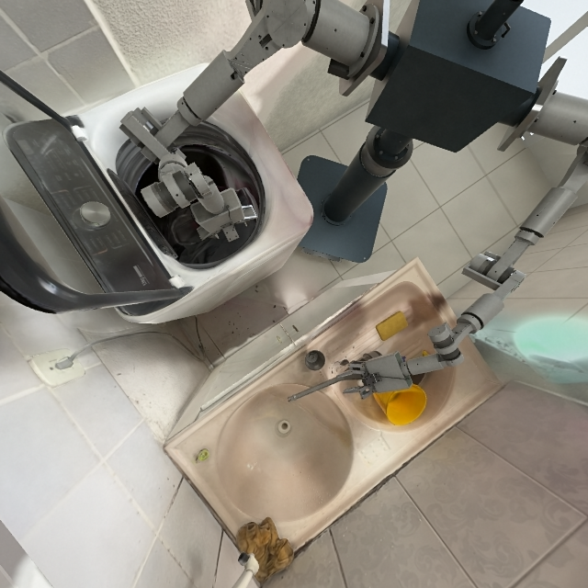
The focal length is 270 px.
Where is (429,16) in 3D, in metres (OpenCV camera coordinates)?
(0.254, -0.521, 0.497)

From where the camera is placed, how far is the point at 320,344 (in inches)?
34.94

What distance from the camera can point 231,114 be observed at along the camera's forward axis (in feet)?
2.557

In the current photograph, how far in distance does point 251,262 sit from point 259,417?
66.0 centimetres

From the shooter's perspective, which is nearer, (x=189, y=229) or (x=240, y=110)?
(x=240, y=110)

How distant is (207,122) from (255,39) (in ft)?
1.473

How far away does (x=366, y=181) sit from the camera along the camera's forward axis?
100.1 centimetres

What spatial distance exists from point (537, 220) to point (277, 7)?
753mm

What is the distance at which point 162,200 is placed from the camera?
395 mm

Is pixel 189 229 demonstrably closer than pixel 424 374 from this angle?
No

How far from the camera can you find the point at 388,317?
96.3 cm

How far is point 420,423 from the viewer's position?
0.929 meters

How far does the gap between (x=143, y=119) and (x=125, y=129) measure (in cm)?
4.2

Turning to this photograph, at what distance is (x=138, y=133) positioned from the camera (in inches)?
21.47

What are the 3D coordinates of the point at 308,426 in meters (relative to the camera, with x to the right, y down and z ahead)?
(0.058, 0.544, 1.087)

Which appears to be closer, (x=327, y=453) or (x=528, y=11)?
(x=528, y=11)

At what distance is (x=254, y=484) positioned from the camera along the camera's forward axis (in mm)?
948
